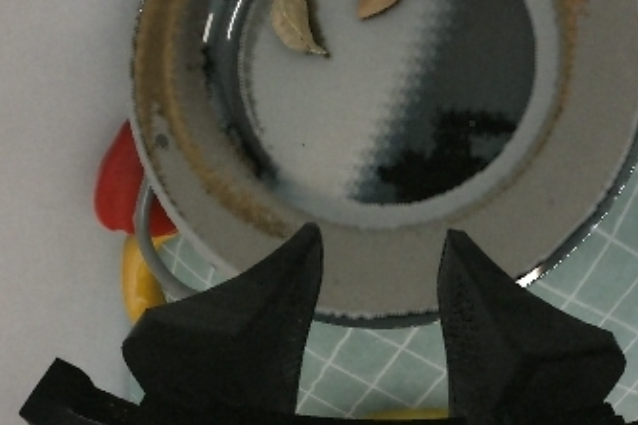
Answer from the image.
| measured fingertip distance to the beige dumpling near <296, 33> | 137 mm |
| pixel <54, 165> lateral offset from jaws | 218 mm to the left |
| in-plane offset from the gripper's centerline to pixel <422, 374> | 33 mm to the right, 158 mm down |
| distance, fingertips to pixel <623, 224> | 172 mm |
| estimated depth of pixel <54, 165> | 171 mm |
